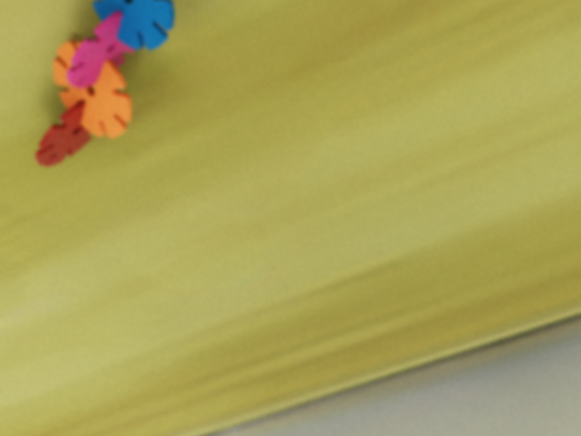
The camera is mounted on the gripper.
Comparing point (27, 226) and point (401, 16), the more distant object is point (27, 226).
The red snowflake block @ (54, 150) sits 15.3 inches from the camera.
The distance from the camera to point (191, 81) is 15.5 inches.
Point (132, 57) has a depth from the camera of 15.0 inches.
The distance from the camera to point (575, 115) is 16.6 inches.
The distance from the camera to point (325, 83) is 15.7 inches.
